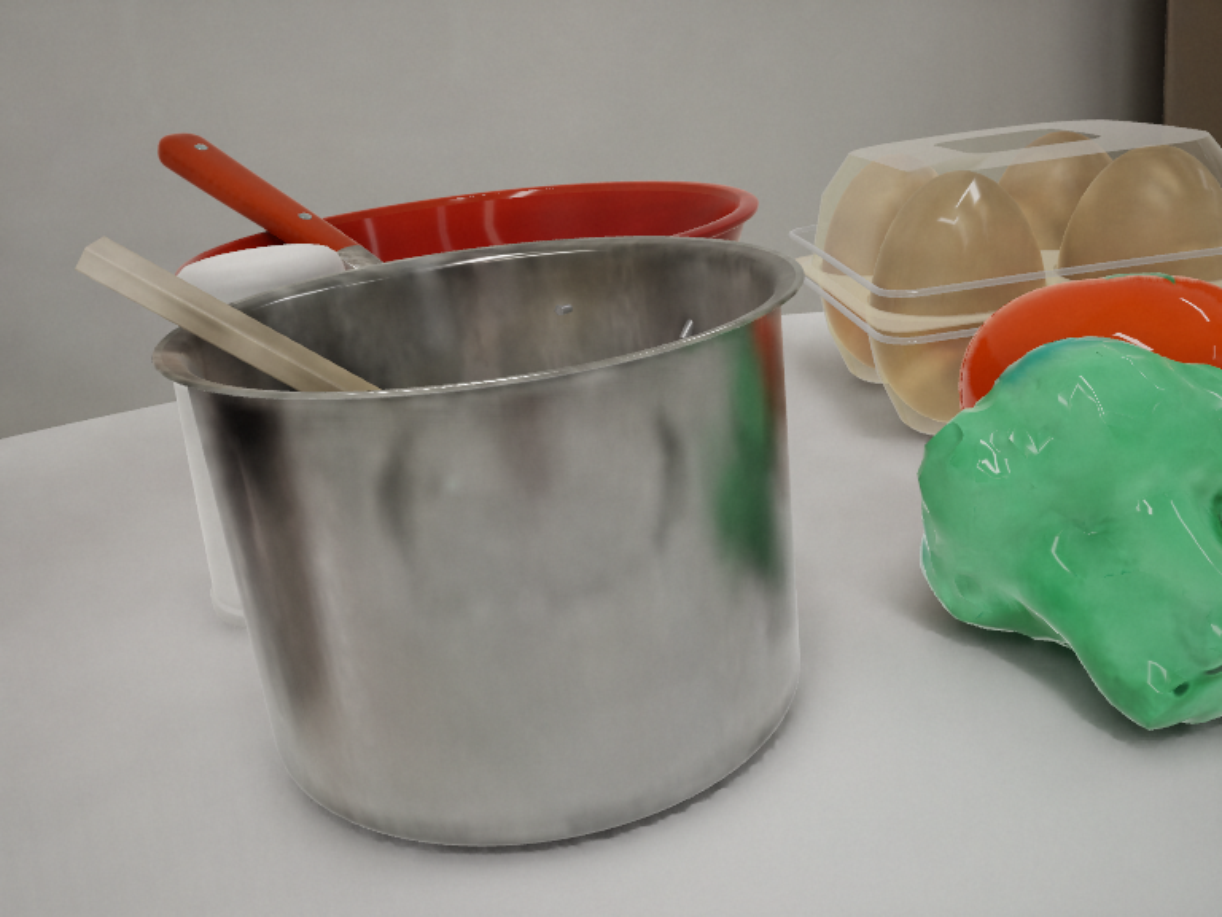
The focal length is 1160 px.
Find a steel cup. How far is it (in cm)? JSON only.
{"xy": [551, 454], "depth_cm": 13.9}
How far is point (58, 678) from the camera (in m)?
0.222
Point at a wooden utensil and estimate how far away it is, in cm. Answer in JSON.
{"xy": [237, 341], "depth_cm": 17.4}
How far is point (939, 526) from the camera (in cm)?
18.5
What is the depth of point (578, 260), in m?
0.216
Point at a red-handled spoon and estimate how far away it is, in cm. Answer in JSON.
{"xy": [269, 202], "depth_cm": 35.8}
